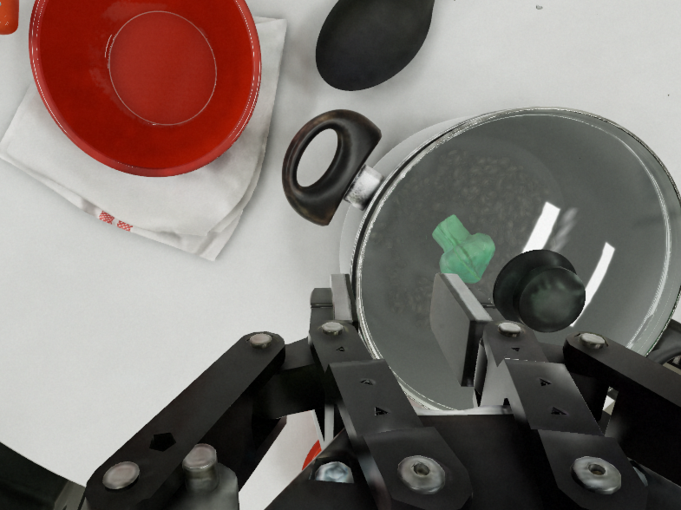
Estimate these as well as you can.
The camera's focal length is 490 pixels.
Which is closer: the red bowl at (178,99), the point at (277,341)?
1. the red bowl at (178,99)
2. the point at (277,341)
2.
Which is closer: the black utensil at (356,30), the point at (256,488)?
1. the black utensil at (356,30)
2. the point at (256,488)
1.
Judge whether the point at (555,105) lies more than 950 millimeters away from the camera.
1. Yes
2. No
2.
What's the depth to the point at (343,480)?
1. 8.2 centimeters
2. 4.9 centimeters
1.
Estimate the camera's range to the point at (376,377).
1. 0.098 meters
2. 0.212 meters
1.
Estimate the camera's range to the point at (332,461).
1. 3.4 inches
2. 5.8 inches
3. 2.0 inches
1.
